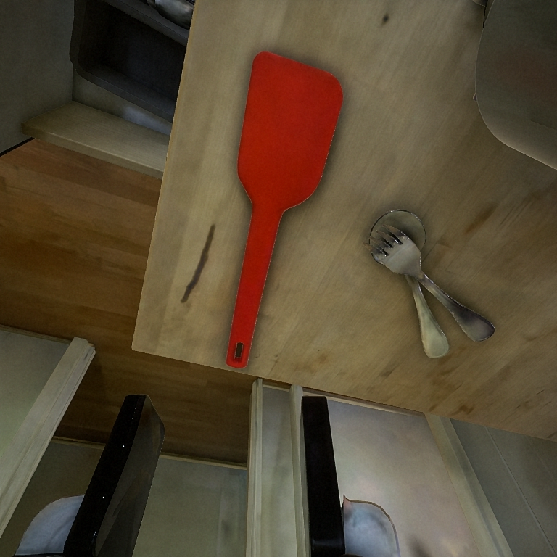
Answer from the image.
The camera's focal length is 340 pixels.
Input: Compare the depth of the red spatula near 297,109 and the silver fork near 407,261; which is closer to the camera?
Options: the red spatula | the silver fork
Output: the red spatula
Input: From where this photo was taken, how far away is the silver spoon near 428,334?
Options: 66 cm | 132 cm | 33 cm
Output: 33 cm
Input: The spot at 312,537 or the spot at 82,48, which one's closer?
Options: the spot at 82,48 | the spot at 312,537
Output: the spot at 312,537
